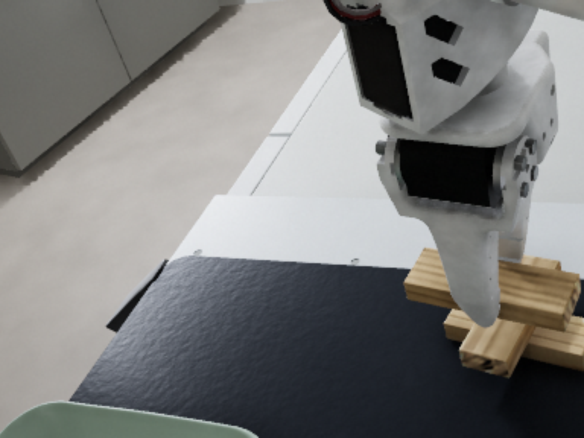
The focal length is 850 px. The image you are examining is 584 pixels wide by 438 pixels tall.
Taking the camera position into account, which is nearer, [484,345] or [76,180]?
[484,345]

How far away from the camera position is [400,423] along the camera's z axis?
360mm

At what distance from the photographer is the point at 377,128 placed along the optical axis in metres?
0.569

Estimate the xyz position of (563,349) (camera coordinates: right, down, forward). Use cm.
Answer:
(11.4, 5.4, 35.4)

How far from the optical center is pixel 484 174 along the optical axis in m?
0.262

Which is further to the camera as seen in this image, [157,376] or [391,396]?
[157,376]

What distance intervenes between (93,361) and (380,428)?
133.7 centimetres

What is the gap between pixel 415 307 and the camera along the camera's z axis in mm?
412

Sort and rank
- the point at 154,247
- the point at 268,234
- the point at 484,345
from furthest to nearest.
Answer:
the point at 154,247, the point at 268,234, the point at 484,345

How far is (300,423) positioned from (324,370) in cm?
3.1

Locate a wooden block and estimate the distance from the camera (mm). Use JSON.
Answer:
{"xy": [523, 288], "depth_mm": 324}

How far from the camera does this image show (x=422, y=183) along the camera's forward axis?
27.8cm

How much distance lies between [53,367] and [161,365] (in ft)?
4.220

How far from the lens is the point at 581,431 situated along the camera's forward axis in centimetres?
33.3

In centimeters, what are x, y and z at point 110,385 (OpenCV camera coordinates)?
(-9.1, 8.3, 42.8)

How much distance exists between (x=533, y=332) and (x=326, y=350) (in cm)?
9.8

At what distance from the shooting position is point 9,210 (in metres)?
2.169

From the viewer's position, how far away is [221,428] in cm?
35.6
